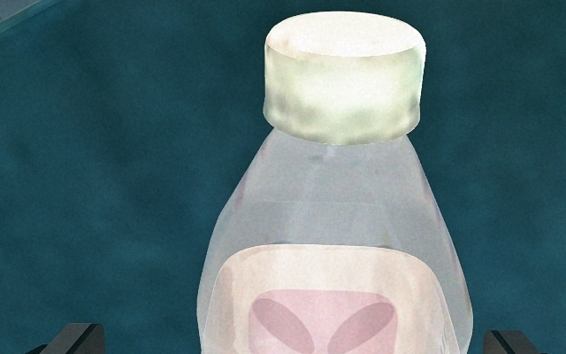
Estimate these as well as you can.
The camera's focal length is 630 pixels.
Checking: how far is the spot at x=479, y=138 from my camera right now?
16.3cm
Checking: how far is the spot at x=463, y=225 from my camera right now?
17.6cm
Checking: how far is the spot at x=4, y=29 from my camera right now?
15.6cm
Checking: how far is the spot at x=483, y=292 from my camera right now?
18.7cm
Checking: how far is the spot at x=338, y=4 from my camera right now?
14.8cm
